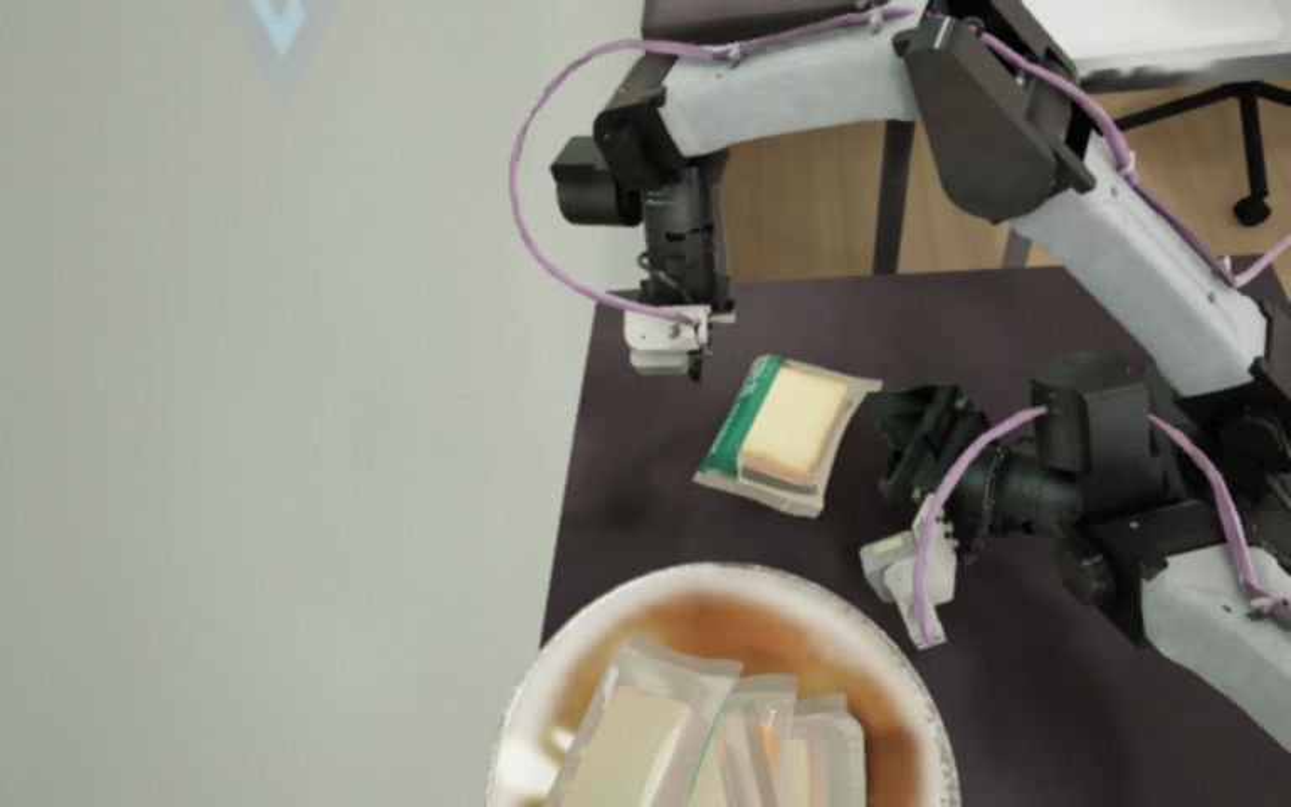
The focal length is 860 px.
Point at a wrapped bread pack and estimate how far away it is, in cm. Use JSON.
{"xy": [792, 424], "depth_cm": 75.8}
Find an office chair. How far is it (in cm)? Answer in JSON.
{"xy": [1248, 216], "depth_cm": 175.6}
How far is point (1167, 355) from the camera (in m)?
0.58
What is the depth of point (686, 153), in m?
0.61
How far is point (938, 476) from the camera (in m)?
0.61
